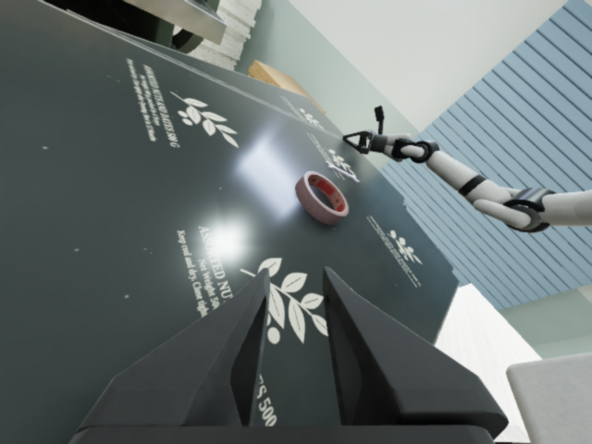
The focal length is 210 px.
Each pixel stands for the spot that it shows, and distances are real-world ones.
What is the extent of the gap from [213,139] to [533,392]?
0.579 m

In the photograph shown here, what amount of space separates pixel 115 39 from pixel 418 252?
668 mm

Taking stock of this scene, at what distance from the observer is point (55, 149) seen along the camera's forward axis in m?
0.154

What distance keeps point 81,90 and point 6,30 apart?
75 mm

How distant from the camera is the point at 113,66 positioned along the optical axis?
0.247m

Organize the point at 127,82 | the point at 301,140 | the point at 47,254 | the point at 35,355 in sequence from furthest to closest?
the point at 301,140 → the point at 127,82 → the point at 47,254 → the point at 35,355

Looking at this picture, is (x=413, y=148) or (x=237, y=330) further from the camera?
(x=413, y=148)

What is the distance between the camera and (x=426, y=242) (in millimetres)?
594

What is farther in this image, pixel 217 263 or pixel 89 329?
pixel 217 263

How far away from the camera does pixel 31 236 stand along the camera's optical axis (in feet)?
0.392

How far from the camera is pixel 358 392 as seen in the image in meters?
0.079

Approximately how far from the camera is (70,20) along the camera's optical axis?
0.250m

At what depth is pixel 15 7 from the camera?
0.211 m

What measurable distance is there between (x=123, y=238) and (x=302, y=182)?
0.737 ft

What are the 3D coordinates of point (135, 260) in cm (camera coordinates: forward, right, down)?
(14.3, -11.0, 2.6)

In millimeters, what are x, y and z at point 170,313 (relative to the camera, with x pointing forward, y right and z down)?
(137, -83, 60)

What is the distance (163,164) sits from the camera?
0.205 meters
